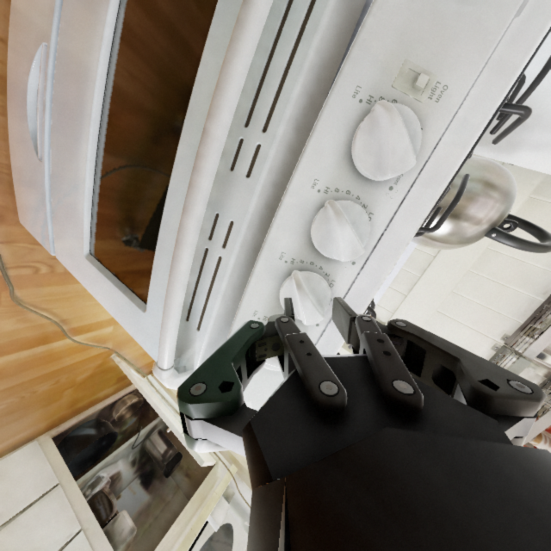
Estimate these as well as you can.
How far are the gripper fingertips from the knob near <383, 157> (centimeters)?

12.9

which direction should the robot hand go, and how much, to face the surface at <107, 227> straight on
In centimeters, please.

left by 33.0, up by 6.2

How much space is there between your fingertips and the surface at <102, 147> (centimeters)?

42.1

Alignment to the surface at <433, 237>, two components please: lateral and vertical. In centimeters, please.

right by 29.8, up by 4.1

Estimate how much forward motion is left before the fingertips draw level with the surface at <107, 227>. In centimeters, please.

19.4

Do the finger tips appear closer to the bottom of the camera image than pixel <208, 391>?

no

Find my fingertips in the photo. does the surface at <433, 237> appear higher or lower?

higher

